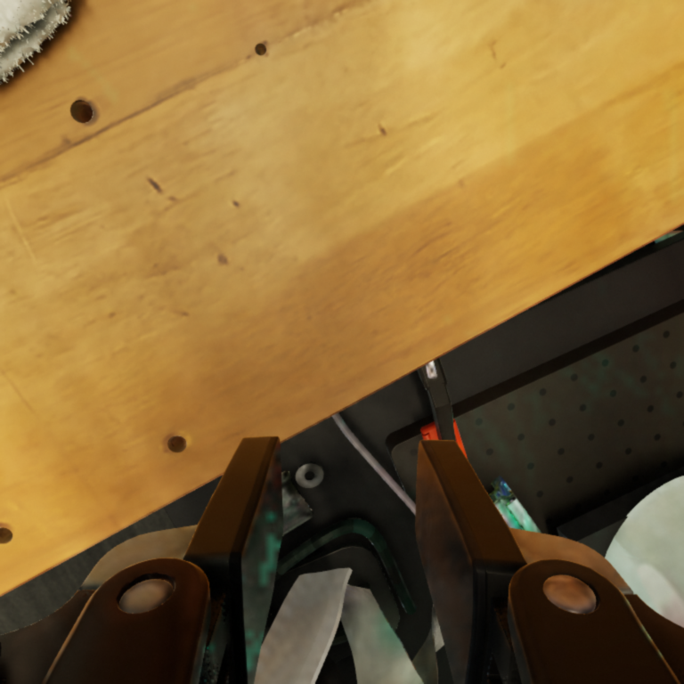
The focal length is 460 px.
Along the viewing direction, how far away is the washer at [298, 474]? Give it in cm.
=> 31.6 cm, roughly.
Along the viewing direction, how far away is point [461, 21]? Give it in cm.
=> 18.1 cm, roughly.
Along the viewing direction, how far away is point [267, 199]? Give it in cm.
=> 18.2 cm, roughly.
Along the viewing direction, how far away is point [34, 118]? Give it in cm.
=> 16.4 cm, roughly.
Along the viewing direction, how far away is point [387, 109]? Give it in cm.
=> 18.3 cm, roughly.
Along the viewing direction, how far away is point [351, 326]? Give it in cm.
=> 19.9 cm, roughly.
